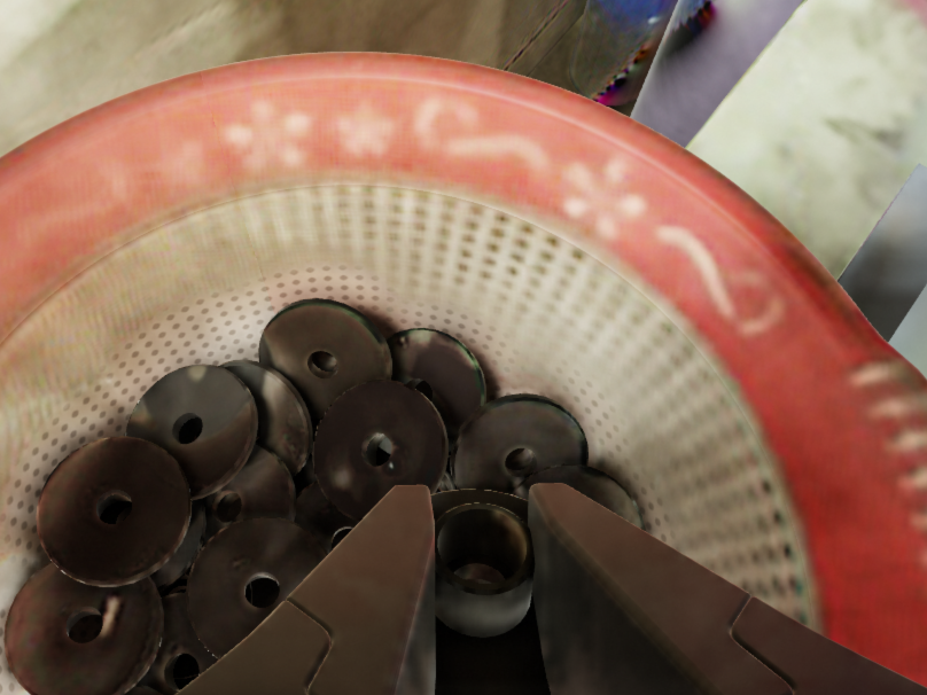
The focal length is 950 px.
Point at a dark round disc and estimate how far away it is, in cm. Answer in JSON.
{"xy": [139, 477], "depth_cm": 19.7}
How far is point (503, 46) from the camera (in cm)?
80.6
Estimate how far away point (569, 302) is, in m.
0.190
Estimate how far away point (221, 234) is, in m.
0.191
